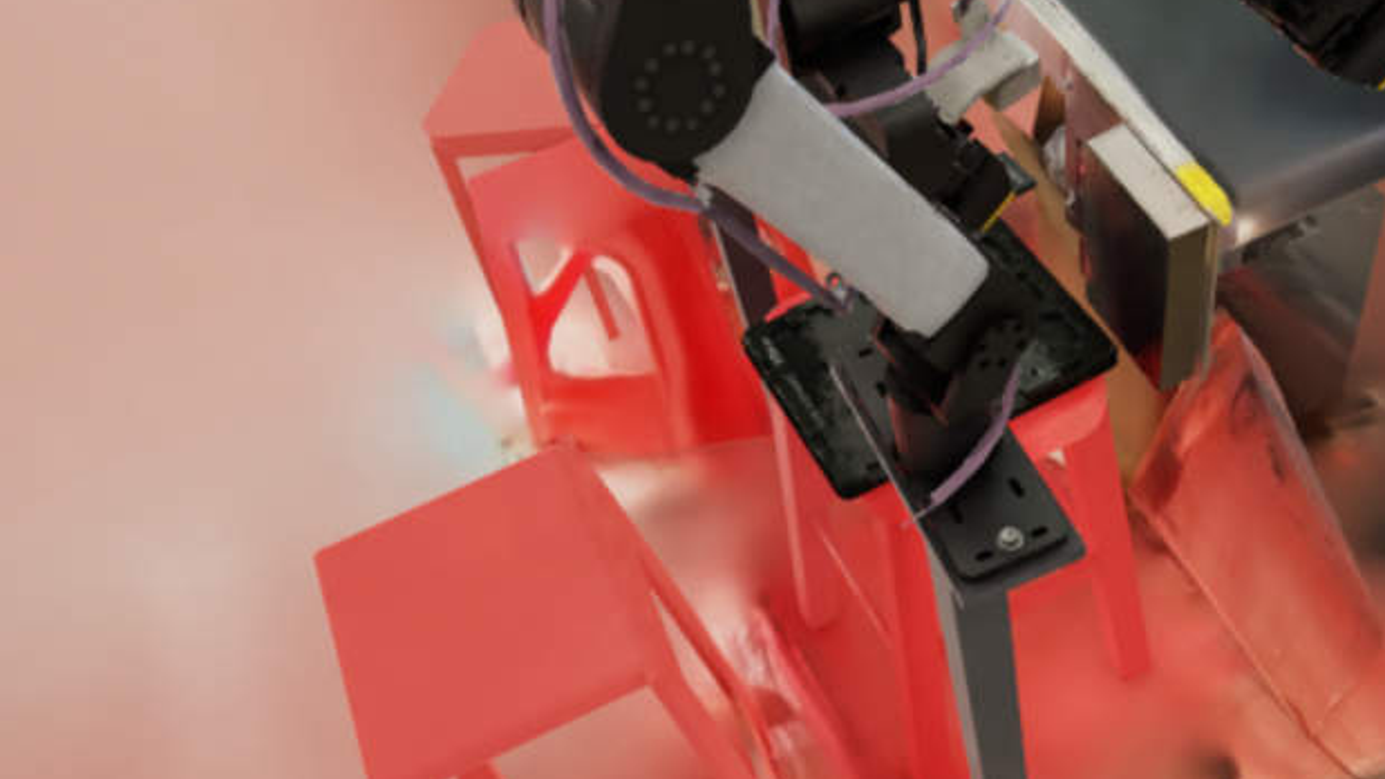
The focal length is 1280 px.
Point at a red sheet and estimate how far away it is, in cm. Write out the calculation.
Pixel: (1195, 491)
Endpoints: (1174, 398), (1371, 664)
Apparent span = √((1371 − 1174)² + (664 − 398)²) = 331 px
True span ≈ 37.5 cm
Depth = focal length × true span ÷ apparent span = 1280 × 37.5 ÷ 331 = 145.0 cm
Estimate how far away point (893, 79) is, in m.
0.78
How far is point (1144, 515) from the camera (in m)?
1.66
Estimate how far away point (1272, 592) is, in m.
1.40
